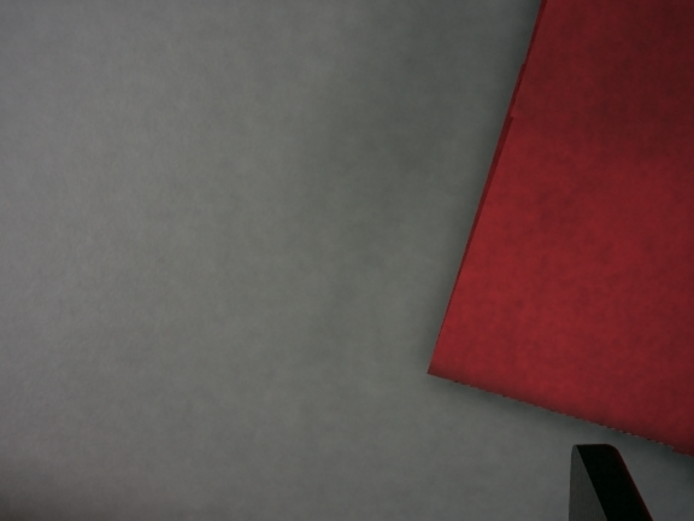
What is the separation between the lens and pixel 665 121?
0.261m

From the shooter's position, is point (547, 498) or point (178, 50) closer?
point (178, 50)

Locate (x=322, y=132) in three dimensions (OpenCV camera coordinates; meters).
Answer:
(-0.006, -0.034, 0.273)

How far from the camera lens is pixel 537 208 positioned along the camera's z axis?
26.9 cm

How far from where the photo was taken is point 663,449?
301mm

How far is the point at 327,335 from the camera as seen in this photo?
0.957 ft

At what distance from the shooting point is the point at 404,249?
0.283m

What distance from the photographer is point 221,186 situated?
27.9 centimetres

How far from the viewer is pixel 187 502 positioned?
12.18 inches

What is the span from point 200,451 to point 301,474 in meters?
0.030

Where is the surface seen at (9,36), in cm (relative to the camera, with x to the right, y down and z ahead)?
(-8.6, -5.7, 26.7)

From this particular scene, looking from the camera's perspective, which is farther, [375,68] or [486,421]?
[486,421]

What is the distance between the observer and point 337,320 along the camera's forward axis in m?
0.290

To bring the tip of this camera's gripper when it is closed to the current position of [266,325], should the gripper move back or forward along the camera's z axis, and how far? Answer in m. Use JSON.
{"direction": "forward", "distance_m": 0.122}

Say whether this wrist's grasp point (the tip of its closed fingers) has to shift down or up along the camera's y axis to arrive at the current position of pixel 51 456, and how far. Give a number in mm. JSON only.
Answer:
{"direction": "down", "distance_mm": 23}

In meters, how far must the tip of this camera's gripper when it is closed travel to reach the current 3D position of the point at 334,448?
0.135

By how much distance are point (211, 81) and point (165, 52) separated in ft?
0.044

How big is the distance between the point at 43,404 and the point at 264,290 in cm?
7.3

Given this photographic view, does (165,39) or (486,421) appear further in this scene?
(486,421)

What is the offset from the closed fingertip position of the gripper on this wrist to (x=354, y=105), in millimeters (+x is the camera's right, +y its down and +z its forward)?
(12, -74, 102)

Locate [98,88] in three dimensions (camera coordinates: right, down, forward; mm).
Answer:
(-64, -44, 271)

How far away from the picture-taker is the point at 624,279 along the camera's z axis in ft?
0.895

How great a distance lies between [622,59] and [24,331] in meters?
0.176

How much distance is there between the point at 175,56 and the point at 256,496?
129mm

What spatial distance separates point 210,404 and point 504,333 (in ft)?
0.282
